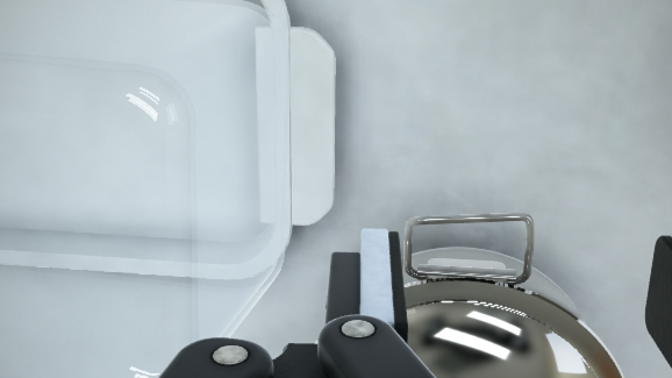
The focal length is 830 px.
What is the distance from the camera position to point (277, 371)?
12.3 cm

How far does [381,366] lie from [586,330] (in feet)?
0.394

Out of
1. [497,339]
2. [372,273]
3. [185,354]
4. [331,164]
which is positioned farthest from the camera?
[331,164]

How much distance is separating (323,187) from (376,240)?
3.10 inches

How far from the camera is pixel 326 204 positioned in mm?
239

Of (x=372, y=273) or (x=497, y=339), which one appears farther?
(x=497, y=339)

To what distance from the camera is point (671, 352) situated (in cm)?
15.7

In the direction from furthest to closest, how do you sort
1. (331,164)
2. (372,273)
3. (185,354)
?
(331,164)
(372,273)
(185,354)

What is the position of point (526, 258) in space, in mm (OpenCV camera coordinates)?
(52, 19, 223)

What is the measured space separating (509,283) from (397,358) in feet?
0.384

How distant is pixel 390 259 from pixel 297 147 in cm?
8.7

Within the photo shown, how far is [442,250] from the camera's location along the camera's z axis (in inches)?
9.75

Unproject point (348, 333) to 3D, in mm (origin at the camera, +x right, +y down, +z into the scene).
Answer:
(2, 21, 121)

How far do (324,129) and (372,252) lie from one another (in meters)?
0.083

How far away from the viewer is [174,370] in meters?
0.114

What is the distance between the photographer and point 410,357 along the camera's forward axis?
4.53 inches

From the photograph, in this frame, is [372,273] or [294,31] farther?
[294,31]

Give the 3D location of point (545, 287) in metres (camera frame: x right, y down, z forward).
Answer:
(0.061, 0.029, 0.238)

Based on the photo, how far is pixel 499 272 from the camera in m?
0.225

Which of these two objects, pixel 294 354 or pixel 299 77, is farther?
pixel 299 77

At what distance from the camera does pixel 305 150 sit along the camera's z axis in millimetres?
234

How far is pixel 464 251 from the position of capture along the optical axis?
0.245 m

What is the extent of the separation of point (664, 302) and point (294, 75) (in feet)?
0.374
